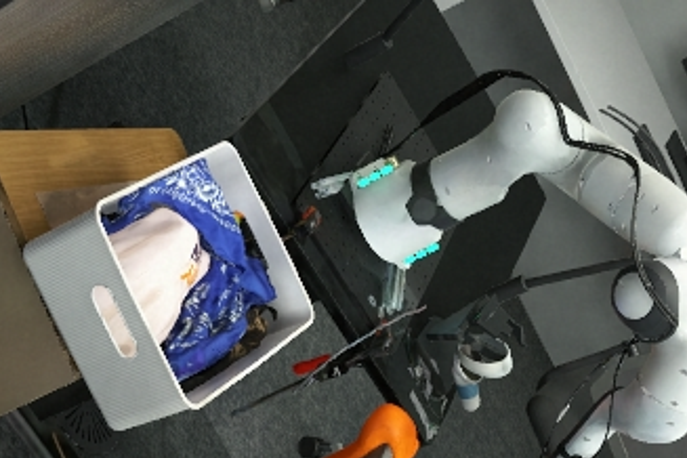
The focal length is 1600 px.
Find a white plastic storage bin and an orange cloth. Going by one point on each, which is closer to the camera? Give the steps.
White plastic storage bin: at (127, 381), depth ≈ 207.1 cm
Orange cloth: at (379, 431), depth ≈ 244.3 cm
Comparison: 207.1 < 244.3
Closer to the camera: white plastic storage bin
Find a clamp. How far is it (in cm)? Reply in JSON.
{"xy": [356, 358], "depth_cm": 257.3}
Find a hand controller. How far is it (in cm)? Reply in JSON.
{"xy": [473, 372], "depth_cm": 266.4}
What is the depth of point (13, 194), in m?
2.117
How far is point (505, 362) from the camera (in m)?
2.671
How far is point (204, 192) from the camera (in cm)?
226.1
